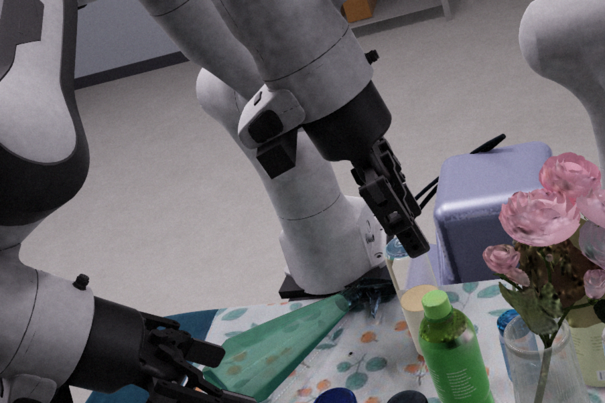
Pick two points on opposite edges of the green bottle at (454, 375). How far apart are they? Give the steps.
Real span ≈ 6.1 cm
Edge pixels: (433, 383), (485, 366)
Span in the image = √((485 − 433)² + (383 − 366)²) = 55 px
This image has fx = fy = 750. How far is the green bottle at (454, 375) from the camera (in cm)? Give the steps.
Distance from the camera = focal length × real span ÷ span in the image = 750 × 6.1 ÷ 55 = 83.2 cm
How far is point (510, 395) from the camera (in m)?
0.94
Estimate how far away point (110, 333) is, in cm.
59.8
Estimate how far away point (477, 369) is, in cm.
83.8
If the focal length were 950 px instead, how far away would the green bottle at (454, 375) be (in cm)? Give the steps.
Distance from the camera = focal length × real span ÷ span in the image = 950 × 6.1 ÷ 55 = 105.4 cm
